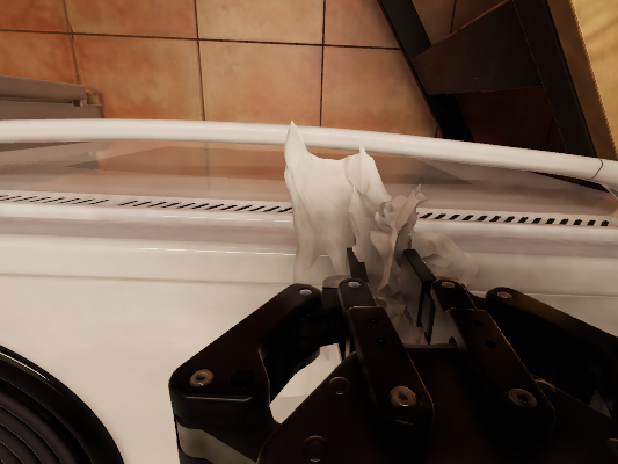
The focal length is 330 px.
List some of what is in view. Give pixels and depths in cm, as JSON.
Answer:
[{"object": "paper towel", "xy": [344, 214], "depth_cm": 16.4}]

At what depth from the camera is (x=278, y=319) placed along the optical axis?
0.100 m

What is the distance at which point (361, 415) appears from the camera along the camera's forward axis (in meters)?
0.071

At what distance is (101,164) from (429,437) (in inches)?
17.36

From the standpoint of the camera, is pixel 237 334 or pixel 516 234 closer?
pixel 237 334

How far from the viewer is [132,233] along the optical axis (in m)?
0.182

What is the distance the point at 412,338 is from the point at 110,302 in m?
0.164

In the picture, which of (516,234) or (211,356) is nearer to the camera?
(211,356)

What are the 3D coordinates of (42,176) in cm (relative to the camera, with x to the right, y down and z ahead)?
(-24.5, -5.1, 31.6)

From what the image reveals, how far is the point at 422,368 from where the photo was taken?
0.277 feet

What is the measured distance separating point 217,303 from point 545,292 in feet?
0.588

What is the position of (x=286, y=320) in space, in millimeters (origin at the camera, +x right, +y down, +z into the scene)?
(-7, 27, 102)

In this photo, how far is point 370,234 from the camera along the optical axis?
0.464ft

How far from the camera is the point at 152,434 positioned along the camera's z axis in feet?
0.725

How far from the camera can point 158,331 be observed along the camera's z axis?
19.4cm

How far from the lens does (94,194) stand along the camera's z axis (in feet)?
0.860

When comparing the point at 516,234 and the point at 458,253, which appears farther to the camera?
the point at 516,234

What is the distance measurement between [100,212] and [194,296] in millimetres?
95
